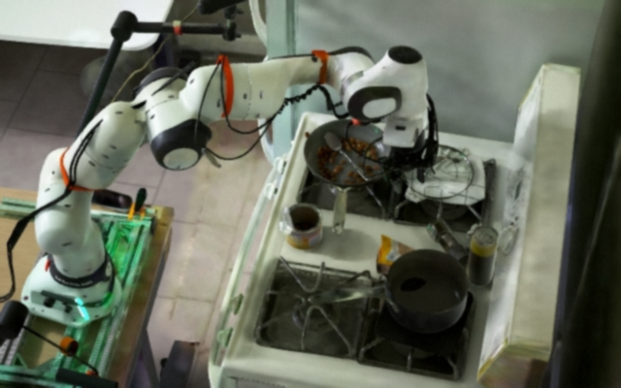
please estimate depth for the dark cooking pot @ x=446, y=284
(in metres) A rough figure will do. Format: JSON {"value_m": 2.4}
Depth estimate for the open can @ x=302, y=211, please. (in metres) A rough figure will do. Format: JSON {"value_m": 2.6}
Let me know whether the spot at pixel x=432, y=351 is farther from the camera than 1 m. Format: JSON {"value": true}
